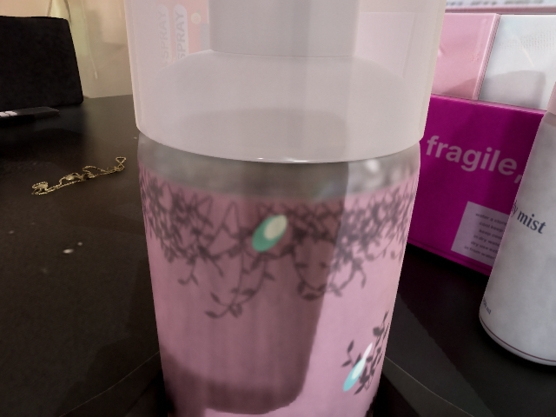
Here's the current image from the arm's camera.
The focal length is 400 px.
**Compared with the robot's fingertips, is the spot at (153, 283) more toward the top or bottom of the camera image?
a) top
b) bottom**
a) top

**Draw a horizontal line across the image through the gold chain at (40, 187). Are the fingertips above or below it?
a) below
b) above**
a) below

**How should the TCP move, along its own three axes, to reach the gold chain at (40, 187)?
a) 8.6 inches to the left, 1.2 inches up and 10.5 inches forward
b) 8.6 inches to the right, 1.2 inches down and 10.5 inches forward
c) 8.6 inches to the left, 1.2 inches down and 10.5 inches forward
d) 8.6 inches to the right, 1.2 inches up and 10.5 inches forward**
c) 8.6 inches to the left, 1.2 inches down and 10.5 inches forward

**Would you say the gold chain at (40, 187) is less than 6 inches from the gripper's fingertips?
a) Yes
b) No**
b) No

